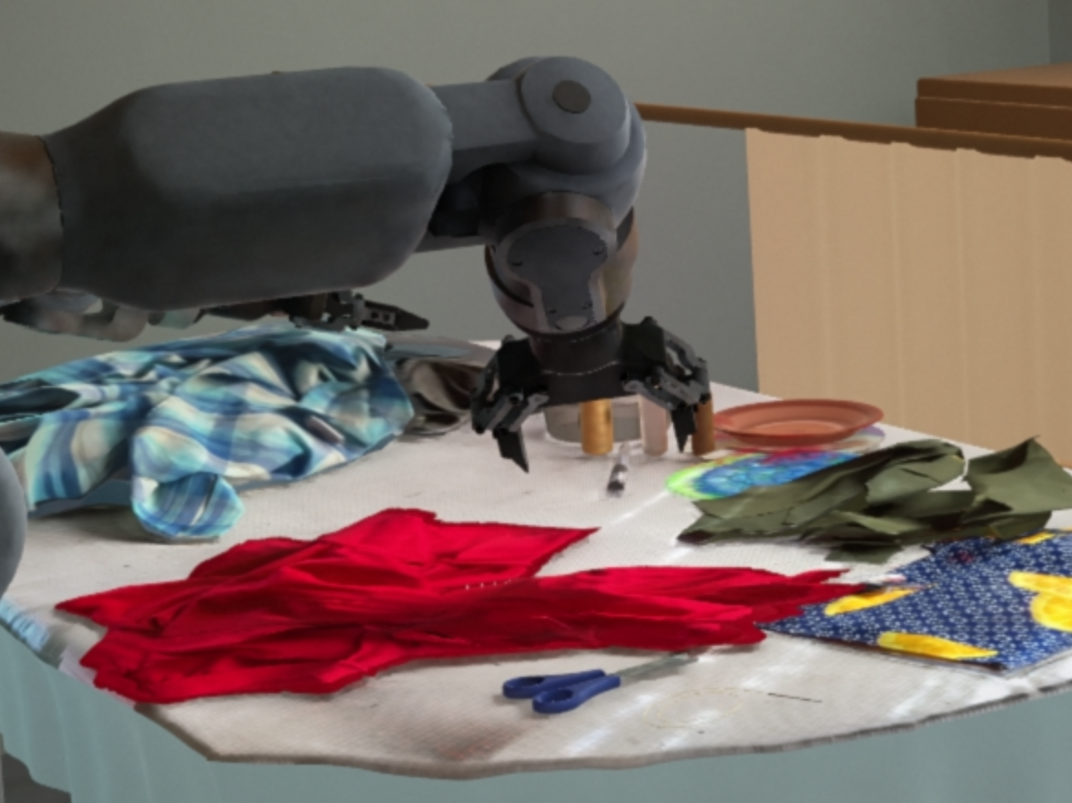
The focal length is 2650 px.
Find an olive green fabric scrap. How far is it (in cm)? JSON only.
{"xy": [895, 492], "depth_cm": 185.7}
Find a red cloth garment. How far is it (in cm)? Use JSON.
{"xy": [364, 628], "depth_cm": 164.9}
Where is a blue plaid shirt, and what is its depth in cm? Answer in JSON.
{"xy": [240, 401], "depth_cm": 219.1}
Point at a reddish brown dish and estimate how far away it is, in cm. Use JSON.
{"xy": [774, 421], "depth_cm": 220.9}
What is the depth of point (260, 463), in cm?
209.9
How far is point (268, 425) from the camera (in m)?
2.140
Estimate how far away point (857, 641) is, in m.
1.581
